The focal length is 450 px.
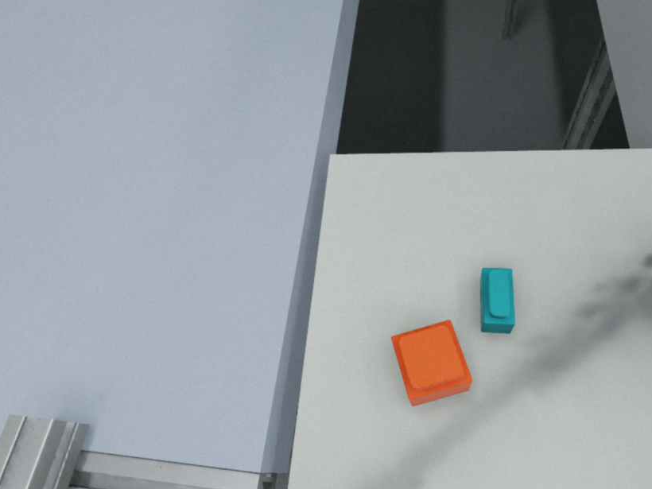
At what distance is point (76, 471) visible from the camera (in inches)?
11.06

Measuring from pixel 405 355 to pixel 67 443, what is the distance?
0.204 meters

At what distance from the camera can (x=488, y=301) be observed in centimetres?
23.4

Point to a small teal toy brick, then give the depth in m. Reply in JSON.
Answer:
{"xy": [494, 314], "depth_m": 0.227}

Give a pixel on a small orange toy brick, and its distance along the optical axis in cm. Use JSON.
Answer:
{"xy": [424, 375], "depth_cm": 21.3}

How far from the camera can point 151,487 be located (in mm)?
267

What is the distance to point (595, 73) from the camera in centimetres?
52.1

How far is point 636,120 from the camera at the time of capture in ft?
1.156

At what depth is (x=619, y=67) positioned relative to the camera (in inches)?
15.21

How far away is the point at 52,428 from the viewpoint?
9.96 inches

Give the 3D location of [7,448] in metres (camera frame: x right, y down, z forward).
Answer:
(-0.170, 0.109, 0.252)

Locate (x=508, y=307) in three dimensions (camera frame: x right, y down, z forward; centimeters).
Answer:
(9.5, 3.3, 22.8)

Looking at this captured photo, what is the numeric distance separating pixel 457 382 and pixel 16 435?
23.7 centimetres

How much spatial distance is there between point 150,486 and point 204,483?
0.039 meters

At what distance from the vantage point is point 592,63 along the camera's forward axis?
52.9cm

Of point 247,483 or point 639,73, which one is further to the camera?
point 639,73

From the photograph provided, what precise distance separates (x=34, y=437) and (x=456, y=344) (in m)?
0.230
